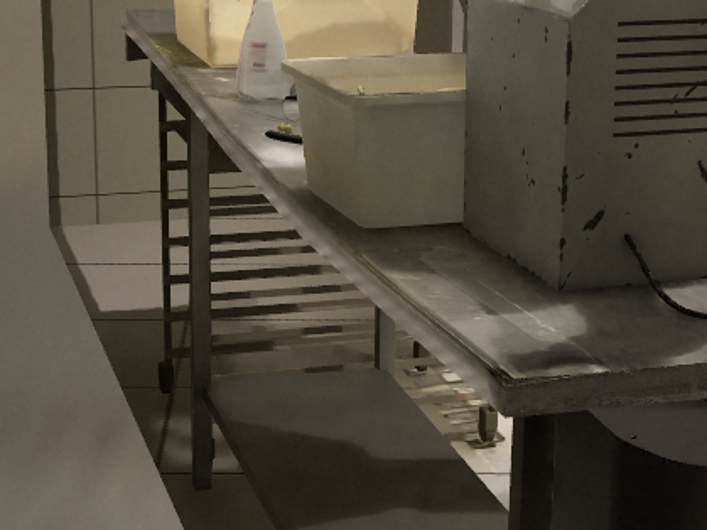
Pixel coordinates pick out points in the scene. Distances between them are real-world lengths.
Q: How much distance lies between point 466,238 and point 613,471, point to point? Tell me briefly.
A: Around 0.7 m.
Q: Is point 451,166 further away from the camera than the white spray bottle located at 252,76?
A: no
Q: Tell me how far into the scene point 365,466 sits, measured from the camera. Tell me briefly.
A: I'd say 3.1 m.
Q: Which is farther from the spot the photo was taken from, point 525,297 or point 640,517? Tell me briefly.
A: I'd go with point 640,517.
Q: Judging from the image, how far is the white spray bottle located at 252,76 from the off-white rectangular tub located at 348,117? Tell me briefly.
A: My estimate is 0.8 m.
